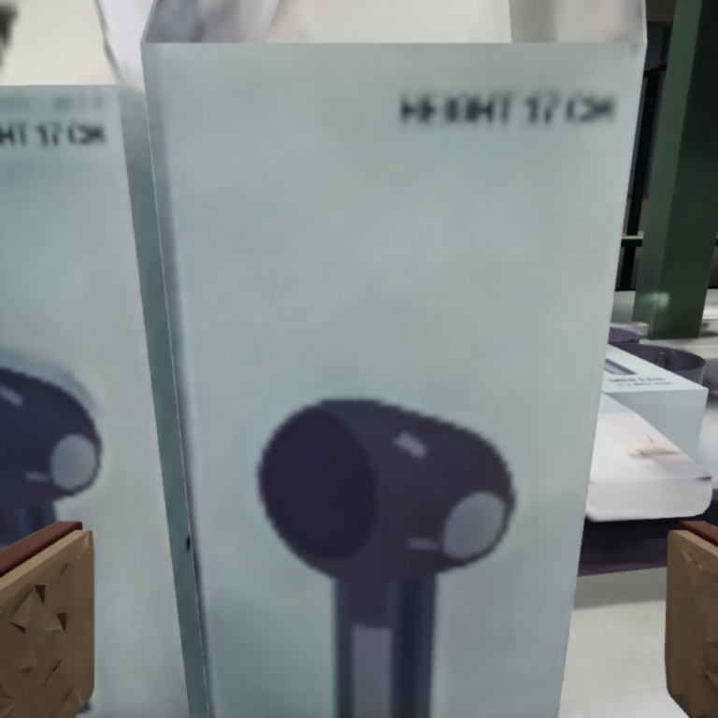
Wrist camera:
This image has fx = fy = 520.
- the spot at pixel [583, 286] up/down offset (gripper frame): 4.5 cm up
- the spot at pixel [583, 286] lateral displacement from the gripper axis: 3.2 cm to the right
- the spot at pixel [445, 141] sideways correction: 0.9 cm to the right
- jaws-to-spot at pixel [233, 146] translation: 2.1 cm to the left, 6.4 cm up, 0.5 cm forward
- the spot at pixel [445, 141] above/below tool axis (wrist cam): 6.5 cm up
